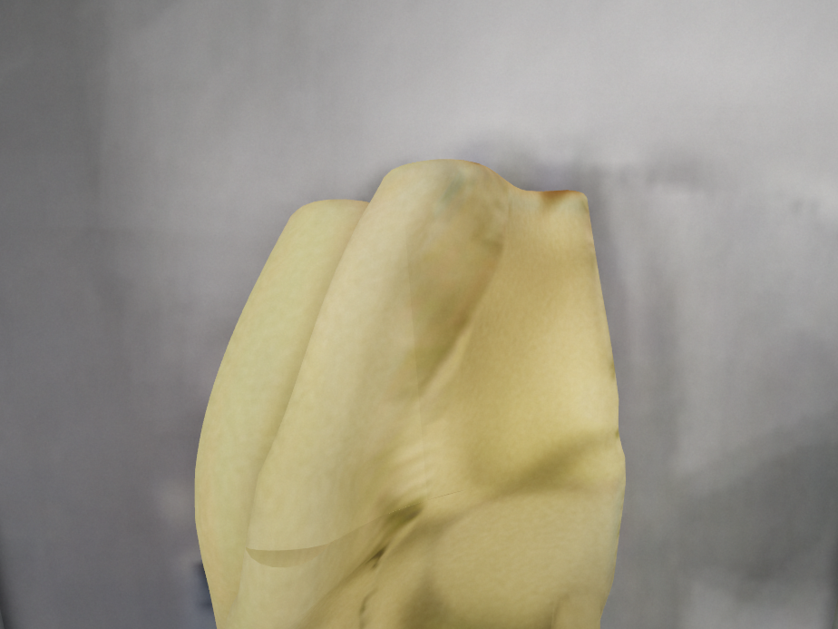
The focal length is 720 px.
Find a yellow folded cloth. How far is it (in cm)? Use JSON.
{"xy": [435, 404], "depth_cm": 10.8}
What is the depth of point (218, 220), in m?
0.16
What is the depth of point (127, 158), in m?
0.15
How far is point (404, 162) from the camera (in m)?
0.16
